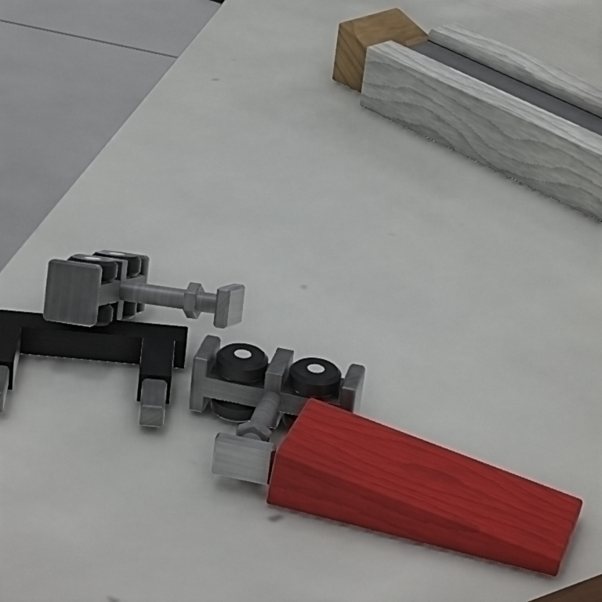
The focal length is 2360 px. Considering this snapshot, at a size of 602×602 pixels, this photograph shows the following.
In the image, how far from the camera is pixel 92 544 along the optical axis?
0.517 meters

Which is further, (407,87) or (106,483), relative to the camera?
(407,87)

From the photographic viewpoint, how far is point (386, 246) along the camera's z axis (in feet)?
2.178

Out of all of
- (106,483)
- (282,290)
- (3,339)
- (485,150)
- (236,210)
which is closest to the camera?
(106,483)

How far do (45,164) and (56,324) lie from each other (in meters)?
1.562

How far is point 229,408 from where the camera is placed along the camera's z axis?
1.858 ft

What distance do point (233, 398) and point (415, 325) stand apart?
0.076 meters

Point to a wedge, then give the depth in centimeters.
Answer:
(451, 498), 53.2 centimeters

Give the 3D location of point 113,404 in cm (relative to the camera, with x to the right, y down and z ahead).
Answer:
(-4.5, 2.5, 57.1)

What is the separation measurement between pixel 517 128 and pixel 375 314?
4.19 inches

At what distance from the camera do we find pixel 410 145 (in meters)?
0.728

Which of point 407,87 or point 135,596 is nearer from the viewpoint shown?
point 135,596

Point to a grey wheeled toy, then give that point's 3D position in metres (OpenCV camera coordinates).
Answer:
[81,302], at (-0.053, 0.000, 0.572)

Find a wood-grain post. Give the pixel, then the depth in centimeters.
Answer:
(473,106), 71.6 centimeters

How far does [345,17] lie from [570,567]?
33.3cm

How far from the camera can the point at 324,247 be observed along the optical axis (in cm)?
65.9

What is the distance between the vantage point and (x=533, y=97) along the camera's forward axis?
2.393 feet

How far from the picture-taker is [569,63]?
2.637 ft

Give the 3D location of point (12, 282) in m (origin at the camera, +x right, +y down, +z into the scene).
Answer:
(-0.076, -0.005, 0.621)

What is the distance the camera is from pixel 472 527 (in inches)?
20.66
